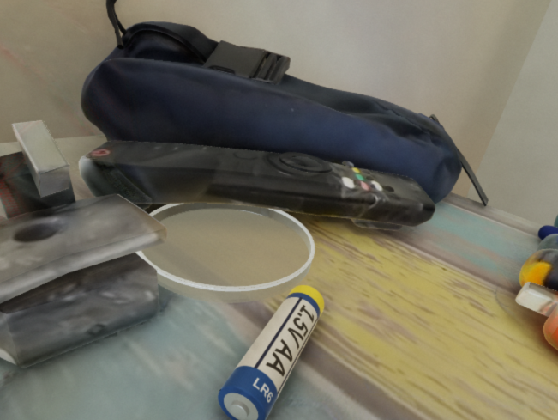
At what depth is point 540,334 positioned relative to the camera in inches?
5.37

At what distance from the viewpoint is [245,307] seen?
0.426ft

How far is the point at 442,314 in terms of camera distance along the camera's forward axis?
140 millimetres

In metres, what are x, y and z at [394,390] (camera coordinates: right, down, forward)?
(0.037, 0.058, 0.103)

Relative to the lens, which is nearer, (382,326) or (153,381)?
(153,381)

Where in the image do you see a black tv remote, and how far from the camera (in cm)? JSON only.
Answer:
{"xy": [212, 173], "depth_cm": 16.5}

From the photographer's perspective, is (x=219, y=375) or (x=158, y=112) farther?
(x=158, y=112)

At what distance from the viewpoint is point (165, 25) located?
0.261 metres

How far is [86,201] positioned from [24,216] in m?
0.018

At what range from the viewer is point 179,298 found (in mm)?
130

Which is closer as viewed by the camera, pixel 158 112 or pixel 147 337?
pixel 147 337

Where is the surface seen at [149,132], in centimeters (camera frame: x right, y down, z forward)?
(-7.6, -4.5, 21.4)

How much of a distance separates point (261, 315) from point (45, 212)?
3.04 inches

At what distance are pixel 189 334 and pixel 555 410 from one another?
12.4 centimetres

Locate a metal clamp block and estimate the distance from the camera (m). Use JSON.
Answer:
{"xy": [66, 268], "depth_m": 0.093}

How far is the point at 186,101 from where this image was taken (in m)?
0.209

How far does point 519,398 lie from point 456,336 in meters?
0.029

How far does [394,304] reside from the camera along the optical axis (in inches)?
5.61

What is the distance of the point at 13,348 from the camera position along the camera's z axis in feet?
0.307
